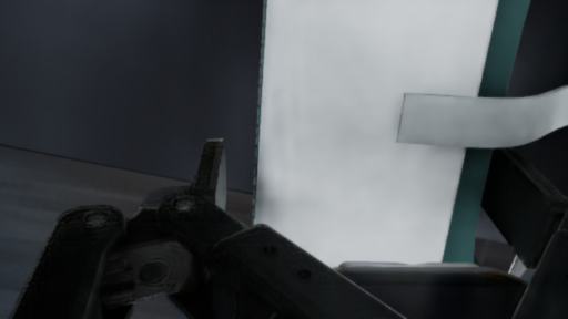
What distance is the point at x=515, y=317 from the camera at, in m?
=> approximately 0.078 meters
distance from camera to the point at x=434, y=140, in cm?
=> approximately 13.1 centimeters
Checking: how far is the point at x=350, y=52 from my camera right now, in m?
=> approximately 0.124 meters
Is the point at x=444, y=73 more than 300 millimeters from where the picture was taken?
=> no
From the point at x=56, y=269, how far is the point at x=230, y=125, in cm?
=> approximately 13.6 centimeters
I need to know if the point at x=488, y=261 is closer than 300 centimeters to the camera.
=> yes
